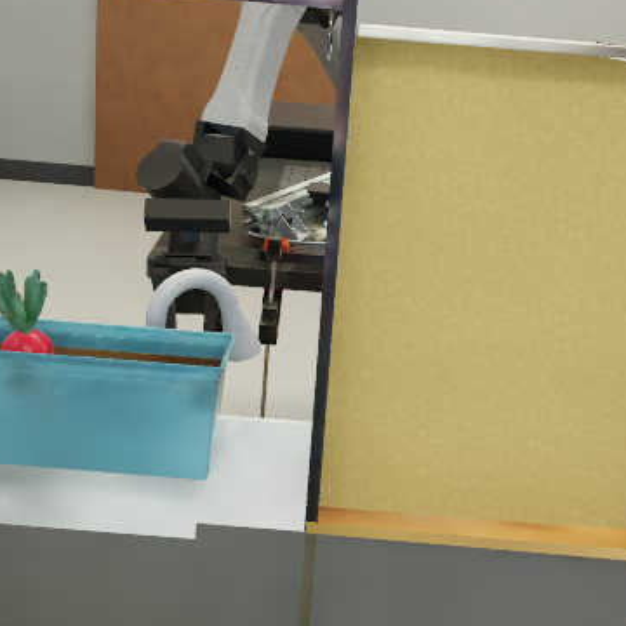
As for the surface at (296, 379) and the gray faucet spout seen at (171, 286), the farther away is the surface at (296, 379).
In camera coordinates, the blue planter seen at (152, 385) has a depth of 124 cm.
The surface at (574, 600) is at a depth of 133 cm.
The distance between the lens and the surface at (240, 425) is 129 cm.
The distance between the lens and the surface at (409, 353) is 129 cm.
